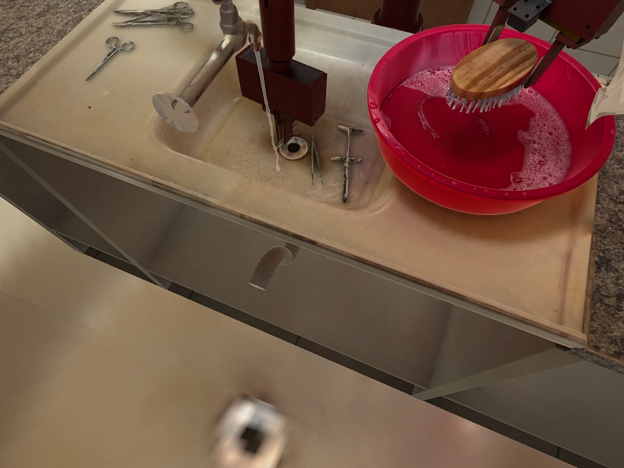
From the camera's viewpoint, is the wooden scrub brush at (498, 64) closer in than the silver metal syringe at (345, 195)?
Yes
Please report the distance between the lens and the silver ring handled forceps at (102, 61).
28.5 inches
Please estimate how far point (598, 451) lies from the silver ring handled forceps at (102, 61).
59.0 inches
